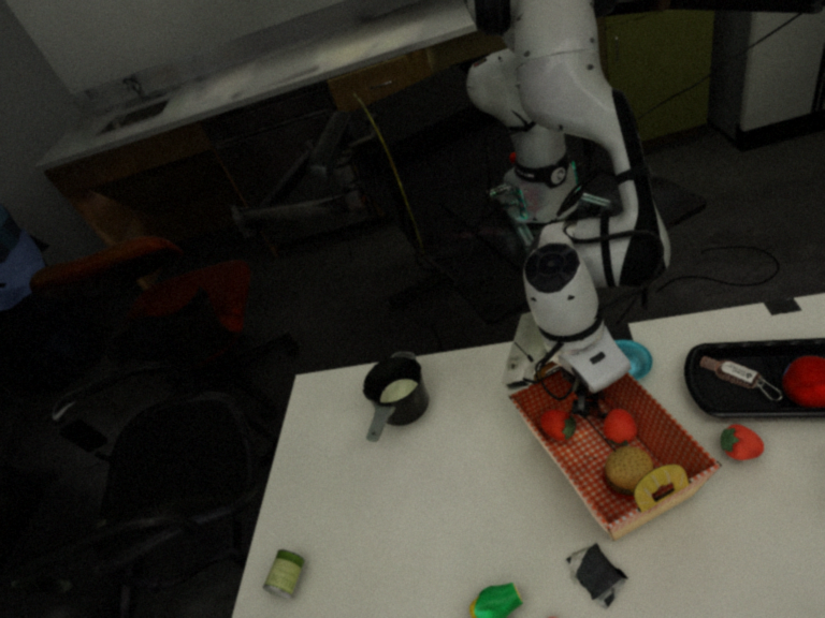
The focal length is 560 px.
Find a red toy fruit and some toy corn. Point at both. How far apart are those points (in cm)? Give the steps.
Red toy fruit: at (750, 444), depth ≈ 80.6 cm
Toy corn: at (495, 600), depth ≈ 75.2 cm
Offset in the image plane ≈ 42.5 cm
Depth offset = 80.6 - 75.2 = 5.4 cm
Straight-line distance = sqrt(offset in the image plane^2 + depth offset^2) = sqrt(42.5^2 + 5.4^2) = 42.8 cm
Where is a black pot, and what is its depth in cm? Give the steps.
Pixel: (389, 372)
Opposite edges: (374, 365), (405, 425)
Apparent size = sqrt((405 - 374)^2 + (425 - 365)^2) = 68 px
Real size ≈ 13.0 cm
Distance = focal length * real size / apparent size = 560 * 13.0 / 68 = 107.1 cm
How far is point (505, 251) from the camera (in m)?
1.33
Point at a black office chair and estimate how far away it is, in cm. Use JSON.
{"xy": [212, 424], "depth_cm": 169.0}
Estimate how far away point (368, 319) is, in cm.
250.6
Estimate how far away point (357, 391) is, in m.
1.16
